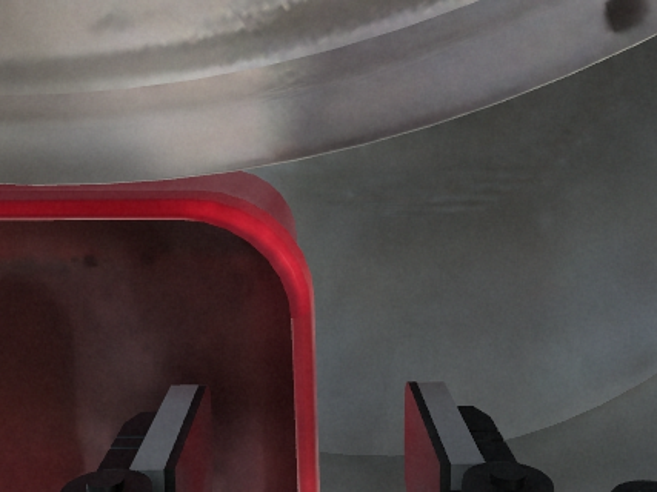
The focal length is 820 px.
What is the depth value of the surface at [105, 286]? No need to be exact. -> 16 centimetres
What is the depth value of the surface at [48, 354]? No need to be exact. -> 17 centimetres
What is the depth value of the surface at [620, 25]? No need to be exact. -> 10 centimetres
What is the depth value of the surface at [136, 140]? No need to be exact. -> 10 centimetres
